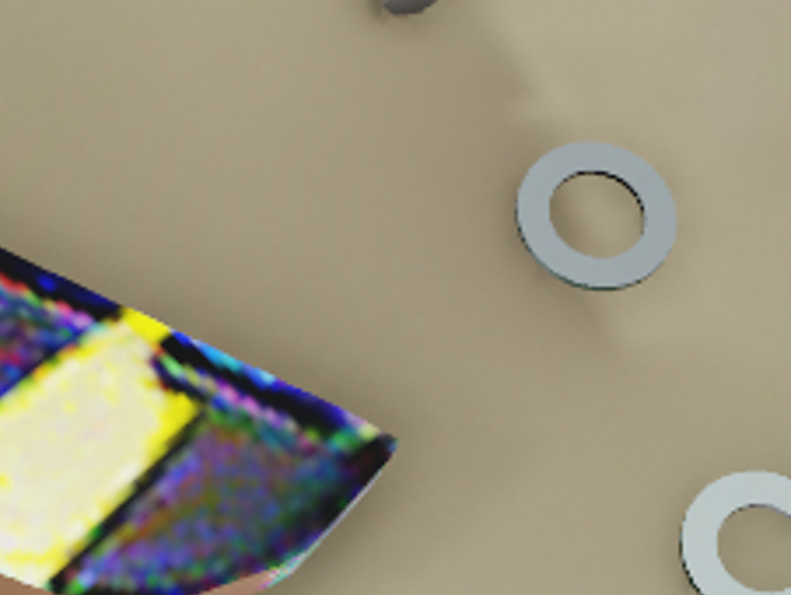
The light grey ring at column 533, row 215 has a width of 2.7 cm.
